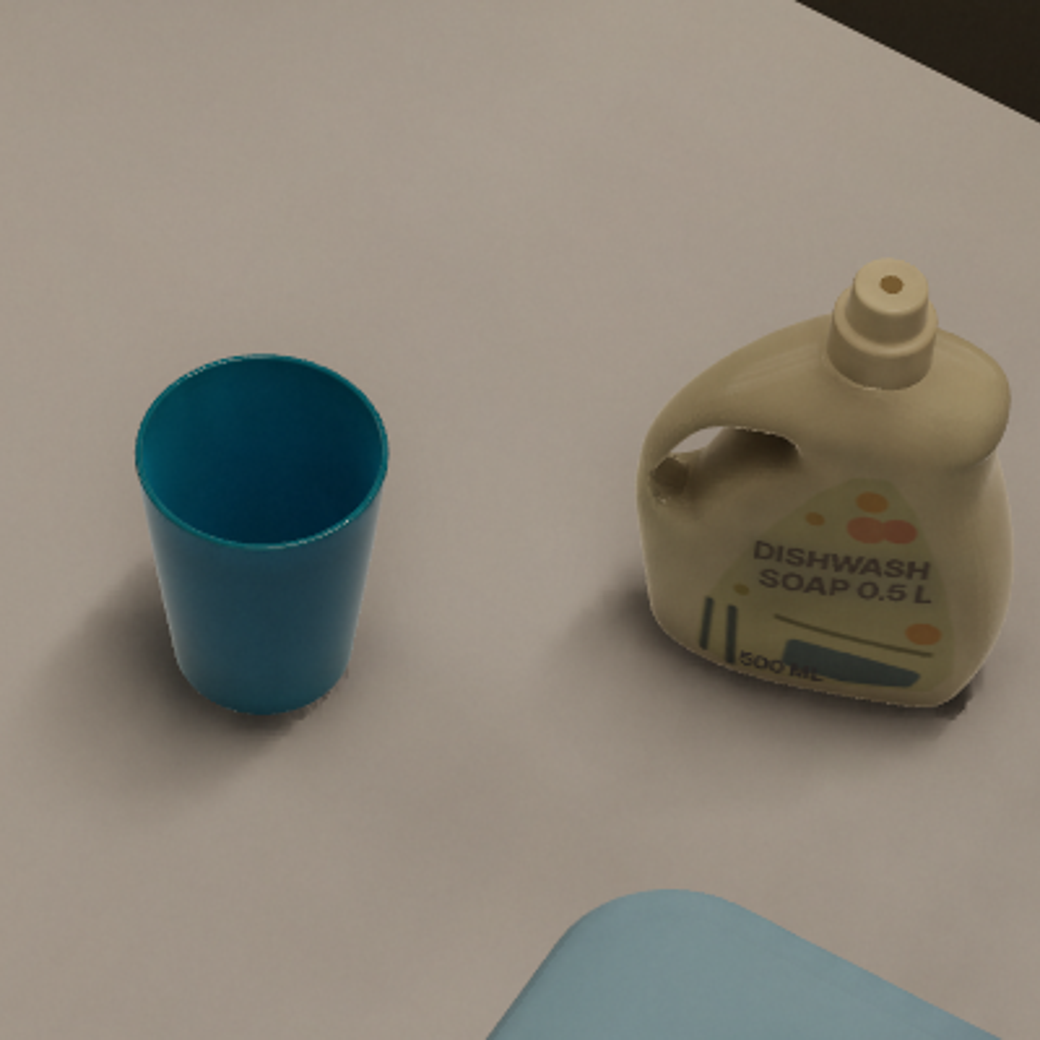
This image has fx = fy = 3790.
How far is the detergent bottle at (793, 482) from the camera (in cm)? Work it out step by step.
Real size ≈ 6.1 cm
Edge pixels: (635, 482), (1005, 482)
Apparent size = 1005 - 635 = 370 px
Distance from the camera = focal length × real size / apparent size = 3790 × 6.1 / 370 = 62.5 cm
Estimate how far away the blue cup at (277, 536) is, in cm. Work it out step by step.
Real size ≈ 6.2 cm
Edge pixels: (242, 356), (311, 704)
Apparent size = √((311 - 242)² + (704 - 356)²) = 355 px
Distance from the camera = focal length × real size / apparent size = 3790 × 6.2 / 355 = 66.2 cm
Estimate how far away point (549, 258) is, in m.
0.71
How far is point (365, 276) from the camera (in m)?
0.71
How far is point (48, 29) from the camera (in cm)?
74.9
